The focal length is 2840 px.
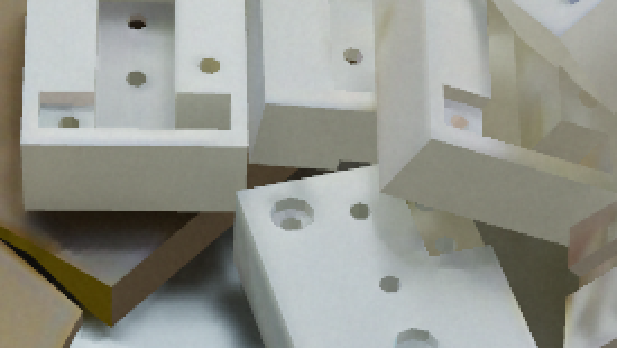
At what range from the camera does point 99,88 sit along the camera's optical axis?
1.175 feet

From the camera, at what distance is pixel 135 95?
0.36m

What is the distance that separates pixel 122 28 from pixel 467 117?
52 millimetres

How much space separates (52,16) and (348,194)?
4.3cm

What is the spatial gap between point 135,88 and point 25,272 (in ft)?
0.10

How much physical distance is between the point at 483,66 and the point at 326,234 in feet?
0.09

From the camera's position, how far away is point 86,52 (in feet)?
1.15

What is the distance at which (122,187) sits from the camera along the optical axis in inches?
13.64

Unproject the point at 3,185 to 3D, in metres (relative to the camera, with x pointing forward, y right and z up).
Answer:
(0.352, -0.038, -0.001)

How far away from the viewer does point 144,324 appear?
350 millimetres

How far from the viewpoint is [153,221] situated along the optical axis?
0.35m

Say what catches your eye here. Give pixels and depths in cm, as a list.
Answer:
- white plastic block (137, 86): 36.3 cm

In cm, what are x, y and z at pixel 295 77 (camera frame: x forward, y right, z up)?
(35.0, -0.2, 1.2)

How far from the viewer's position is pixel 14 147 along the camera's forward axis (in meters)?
0.36

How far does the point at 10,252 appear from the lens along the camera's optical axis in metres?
0.35
